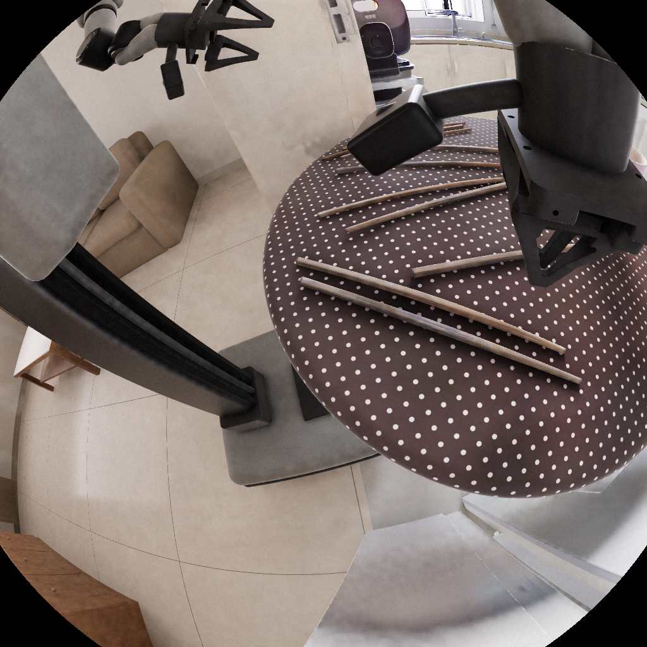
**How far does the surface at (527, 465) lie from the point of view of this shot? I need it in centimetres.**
12.7

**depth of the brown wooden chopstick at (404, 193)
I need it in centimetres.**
27.2

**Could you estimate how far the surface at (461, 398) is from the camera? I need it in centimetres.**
16.6

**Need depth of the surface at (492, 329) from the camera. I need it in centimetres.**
18.2

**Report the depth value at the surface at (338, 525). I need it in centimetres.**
70.2

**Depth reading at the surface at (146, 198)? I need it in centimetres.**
131.0

